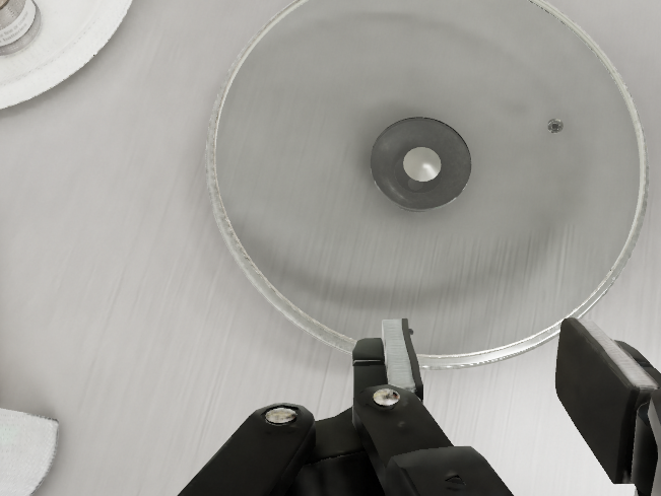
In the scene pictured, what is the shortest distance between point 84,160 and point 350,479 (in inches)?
14.15

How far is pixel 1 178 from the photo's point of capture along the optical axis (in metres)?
0.41

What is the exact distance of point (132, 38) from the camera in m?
0.45

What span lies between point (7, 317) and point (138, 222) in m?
0.09

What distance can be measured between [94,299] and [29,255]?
0.05 meters

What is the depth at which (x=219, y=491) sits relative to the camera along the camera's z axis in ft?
0.30

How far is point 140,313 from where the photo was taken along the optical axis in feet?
1.26

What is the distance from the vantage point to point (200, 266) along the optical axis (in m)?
0.39

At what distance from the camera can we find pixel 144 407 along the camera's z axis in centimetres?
36.7

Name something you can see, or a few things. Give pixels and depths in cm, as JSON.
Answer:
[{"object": "lid", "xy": [348, 112], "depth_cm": 38.9}]

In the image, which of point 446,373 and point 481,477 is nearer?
point 481,477

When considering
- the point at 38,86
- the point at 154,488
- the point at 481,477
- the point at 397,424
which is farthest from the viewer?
the point at 38,86

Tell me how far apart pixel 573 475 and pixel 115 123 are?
34.9cm

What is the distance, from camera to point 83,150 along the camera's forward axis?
419 mm

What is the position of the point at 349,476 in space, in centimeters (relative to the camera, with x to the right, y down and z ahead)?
(0.3, 3.9, 10.9)

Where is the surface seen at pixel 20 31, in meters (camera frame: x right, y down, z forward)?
(-0.203, -0.142, 0.430)

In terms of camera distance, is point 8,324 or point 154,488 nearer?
point 154,488

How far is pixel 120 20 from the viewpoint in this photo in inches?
16.83
